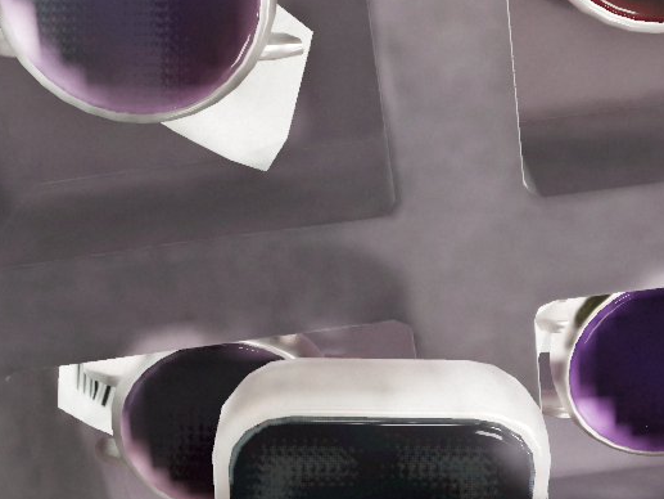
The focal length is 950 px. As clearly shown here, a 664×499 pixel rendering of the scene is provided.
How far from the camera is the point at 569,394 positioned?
162 mm

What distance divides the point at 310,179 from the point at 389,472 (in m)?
0.054

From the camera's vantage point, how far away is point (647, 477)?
0.604 feet

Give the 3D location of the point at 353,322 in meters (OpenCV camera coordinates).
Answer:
(0.003, 0.010, 0.136)

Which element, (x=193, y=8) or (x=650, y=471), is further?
(x=650, y=471)

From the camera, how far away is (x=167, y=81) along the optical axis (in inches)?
5.33

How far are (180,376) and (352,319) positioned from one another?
0.039 m

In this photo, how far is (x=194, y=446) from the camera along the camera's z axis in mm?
167

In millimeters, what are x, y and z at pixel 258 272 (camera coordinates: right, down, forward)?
(-10, 3, 132)

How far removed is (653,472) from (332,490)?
103 millimetres

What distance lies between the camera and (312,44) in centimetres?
14.6

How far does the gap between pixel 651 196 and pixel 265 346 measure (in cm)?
6.7

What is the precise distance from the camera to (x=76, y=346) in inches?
5.40

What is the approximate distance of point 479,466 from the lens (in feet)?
0.337

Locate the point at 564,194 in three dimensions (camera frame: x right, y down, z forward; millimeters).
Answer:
(32, -7, 128)

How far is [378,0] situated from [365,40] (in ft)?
0.107

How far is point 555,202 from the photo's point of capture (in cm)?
12.7

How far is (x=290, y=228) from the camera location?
0.427 ft

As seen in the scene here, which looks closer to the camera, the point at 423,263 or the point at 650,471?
the point at 423,263

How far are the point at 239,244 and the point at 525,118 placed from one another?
0.175ft

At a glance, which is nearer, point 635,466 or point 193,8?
point 193,8
